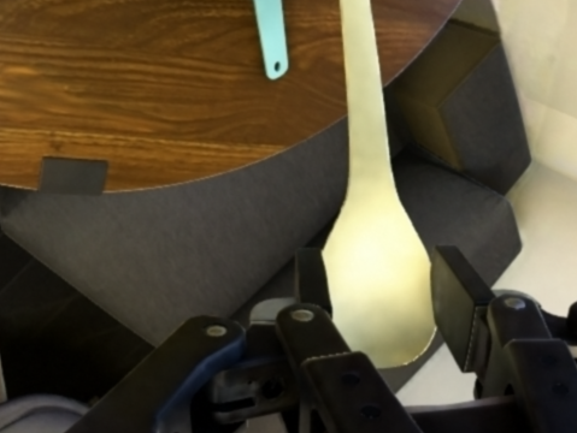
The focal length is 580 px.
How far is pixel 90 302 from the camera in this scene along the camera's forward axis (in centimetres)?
170.5

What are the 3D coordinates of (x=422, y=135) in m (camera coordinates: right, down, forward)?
(0.362, -0.215, 1.521)

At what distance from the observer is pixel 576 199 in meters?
1.613

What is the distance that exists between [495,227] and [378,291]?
4.236 ft

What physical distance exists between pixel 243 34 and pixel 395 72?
17.3 cm

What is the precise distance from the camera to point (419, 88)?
1.386 m

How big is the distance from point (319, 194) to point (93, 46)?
1.142 metres

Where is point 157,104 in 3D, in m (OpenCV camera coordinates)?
(-0.095, -0.080, 0.404)

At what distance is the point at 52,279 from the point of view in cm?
159.3

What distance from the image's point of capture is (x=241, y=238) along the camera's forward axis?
1405 mm

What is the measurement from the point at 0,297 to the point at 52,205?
607mm

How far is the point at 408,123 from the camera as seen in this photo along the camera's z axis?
153.1cm

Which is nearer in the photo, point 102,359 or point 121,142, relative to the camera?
point 121,142

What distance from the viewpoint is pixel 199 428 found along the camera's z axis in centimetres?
11.9

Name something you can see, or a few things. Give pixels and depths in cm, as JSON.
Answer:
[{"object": "beige spoon", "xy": [402, 321], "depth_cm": 16.8}]

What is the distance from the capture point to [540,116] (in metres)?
1.549

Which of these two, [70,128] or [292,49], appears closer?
[70,128]

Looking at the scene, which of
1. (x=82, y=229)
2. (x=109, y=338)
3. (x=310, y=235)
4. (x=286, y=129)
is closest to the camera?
(x=286, y=129)
